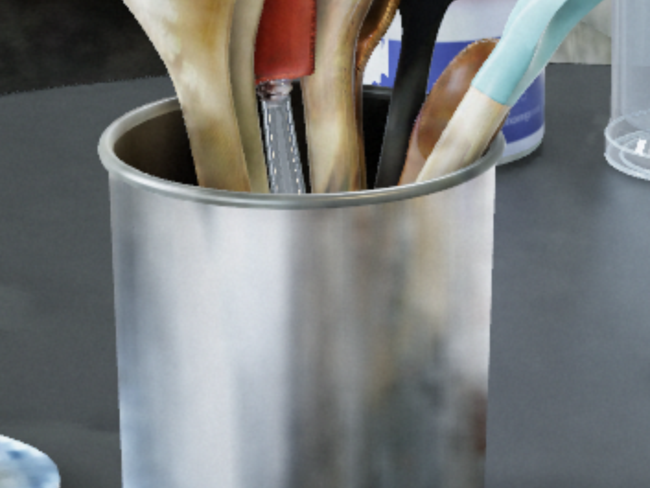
Operator: How much distance separates the camera from the wooden spatula @ (236,61)? Write numbers in words.
Robot: one hundred thirty centimetres
Operator: i need the depth for the wooden utensil @ (183,30)
Write numbers in words.
Robot: one hundred thirty centimetres
Operator: Would you say the surface at (343,334) is behind the surface at (551,415), depth-wise, from the camera's view?
Robot: no
Operator: depth of the surface at (190,35)
Write numbers in words.
Robot: one hundred thirty centimetres
Operator: In this image, which is closer: the surface at (501,238) or the surface at (404,120)?
Robot: the surface at (404,120)
Operator: What's the spatial distance between the wooden spatula @ (236,61) and the surface at (177,433)? Write numbers in words.
Robot: fifteen centimetres
Operator: How far does the surface at (507,94) lie from the point of view of this shot? Write numbers in words.
Robot: one hundred twenty-three centimetres
